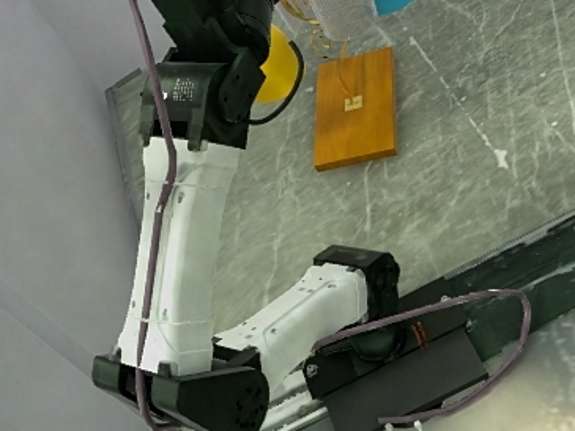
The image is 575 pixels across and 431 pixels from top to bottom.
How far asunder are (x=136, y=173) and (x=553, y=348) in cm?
73.3

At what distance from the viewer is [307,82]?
132.8 centimetres

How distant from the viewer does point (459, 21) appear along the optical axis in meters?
1.27

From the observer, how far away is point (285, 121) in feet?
4.25

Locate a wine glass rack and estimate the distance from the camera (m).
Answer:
(370, 92), 1.234 m

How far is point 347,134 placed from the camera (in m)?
1.20

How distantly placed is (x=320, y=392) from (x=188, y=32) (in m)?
0.49

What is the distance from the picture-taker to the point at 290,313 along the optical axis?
790mm

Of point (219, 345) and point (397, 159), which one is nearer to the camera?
point (219, 345)

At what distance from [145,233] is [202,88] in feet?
0.40

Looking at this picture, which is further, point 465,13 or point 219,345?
point 465,13

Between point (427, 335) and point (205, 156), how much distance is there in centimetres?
44.0

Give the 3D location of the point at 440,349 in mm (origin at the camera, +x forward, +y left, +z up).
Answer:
(951, -173, -152)

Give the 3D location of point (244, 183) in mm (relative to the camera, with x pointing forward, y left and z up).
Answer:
(1251, 64, 49)

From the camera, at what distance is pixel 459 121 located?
1.16 meters

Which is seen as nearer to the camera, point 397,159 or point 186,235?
point 186,235

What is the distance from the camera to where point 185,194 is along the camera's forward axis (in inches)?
24.78

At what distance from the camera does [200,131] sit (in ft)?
2.03
